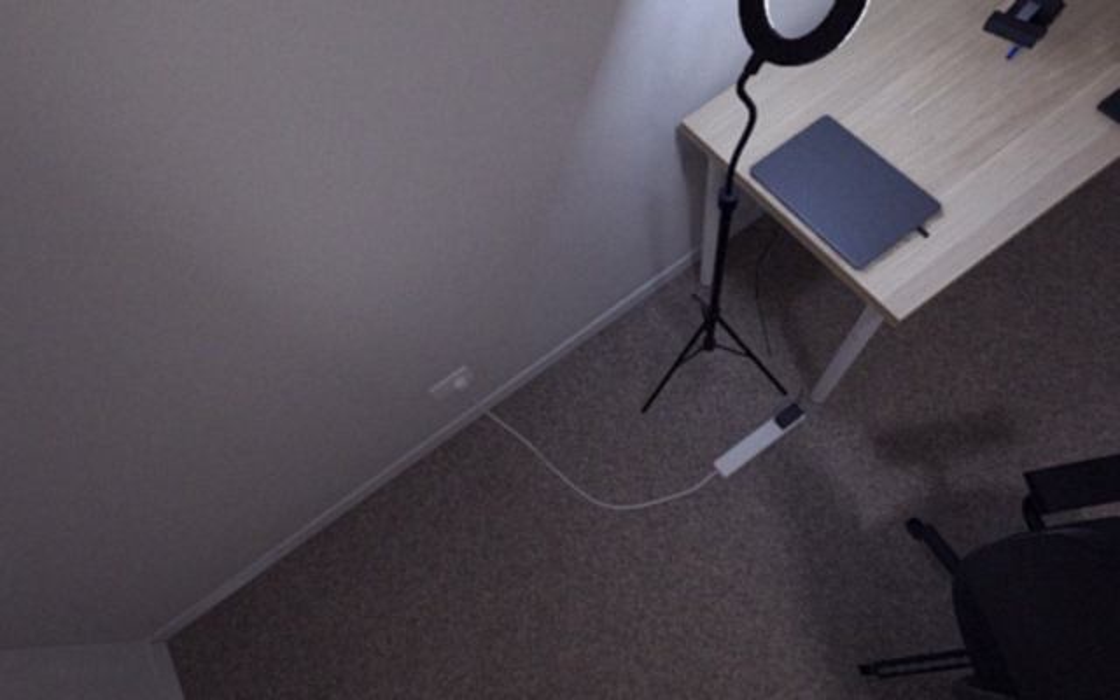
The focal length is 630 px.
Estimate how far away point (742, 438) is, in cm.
179.7
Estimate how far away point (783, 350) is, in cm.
187.3
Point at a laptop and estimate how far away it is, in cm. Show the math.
Location: (830, 195)
Edges: (789, 139), (900, 239)
Apparent size = √((900 - 789)² + (239 - 139)²) = 149 px
True size ≈ 29.9 cm
Distance from the camera = focal length · true size / apparent size = 630 · 29.9 / 149 = 126.4 cm
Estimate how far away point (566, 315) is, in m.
1.806
